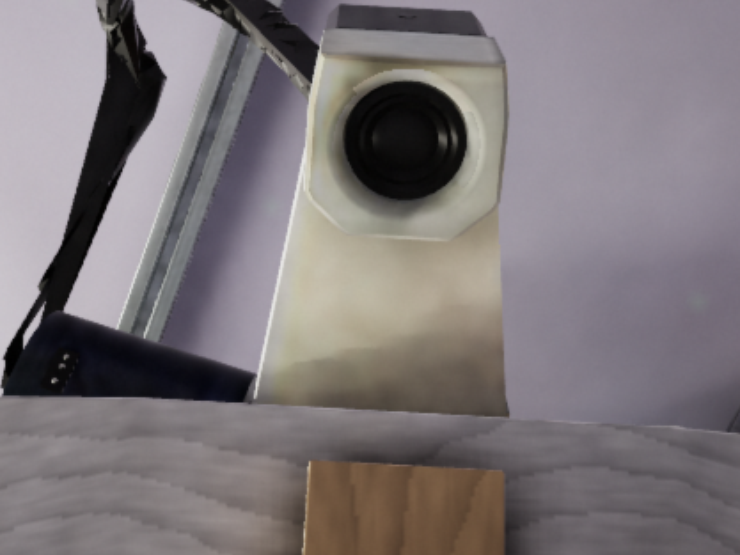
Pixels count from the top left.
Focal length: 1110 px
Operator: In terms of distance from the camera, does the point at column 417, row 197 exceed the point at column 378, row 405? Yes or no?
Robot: no
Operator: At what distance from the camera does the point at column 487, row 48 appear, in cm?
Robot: 18.6
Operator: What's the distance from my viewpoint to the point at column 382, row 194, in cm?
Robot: 18.9
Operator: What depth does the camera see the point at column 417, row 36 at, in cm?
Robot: 19.2
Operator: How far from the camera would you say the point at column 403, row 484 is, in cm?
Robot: 11.3
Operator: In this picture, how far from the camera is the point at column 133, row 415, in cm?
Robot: 12.4
